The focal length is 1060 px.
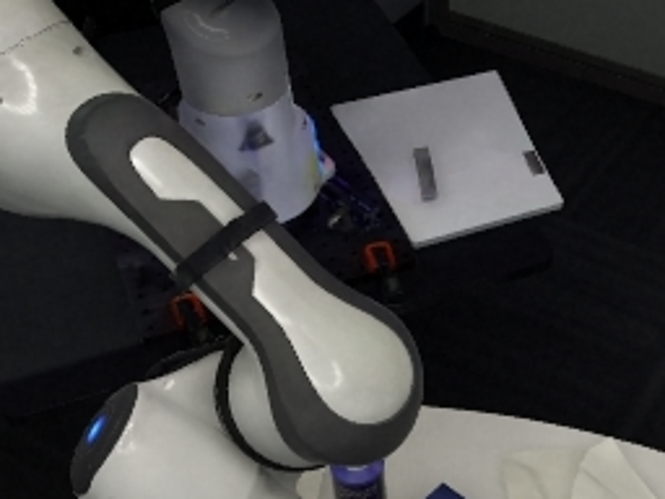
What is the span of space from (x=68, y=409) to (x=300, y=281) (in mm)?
549

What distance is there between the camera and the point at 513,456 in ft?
3.772

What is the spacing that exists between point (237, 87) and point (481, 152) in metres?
0.361

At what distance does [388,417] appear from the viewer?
24.08 inches

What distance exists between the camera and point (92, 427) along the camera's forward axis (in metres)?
0.669

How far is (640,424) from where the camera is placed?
6.724 feet

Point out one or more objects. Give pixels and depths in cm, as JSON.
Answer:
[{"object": "board", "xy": [435, 146], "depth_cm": 133.0}]

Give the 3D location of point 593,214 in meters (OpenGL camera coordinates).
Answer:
(0.638, 0.088, -2.537)

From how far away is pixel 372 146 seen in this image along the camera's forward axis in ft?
4.392

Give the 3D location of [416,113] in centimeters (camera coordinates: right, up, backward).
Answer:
(11.1, 17.7, -138.5)

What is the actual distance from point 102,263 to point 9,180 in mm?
601

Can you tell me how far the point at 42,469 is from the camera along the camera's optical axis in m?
2.101

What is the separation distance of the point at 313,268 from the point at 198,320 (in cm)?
48.2

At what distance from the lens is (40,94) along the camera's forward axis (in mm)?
628

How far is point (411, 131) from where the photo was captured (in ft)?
4.452
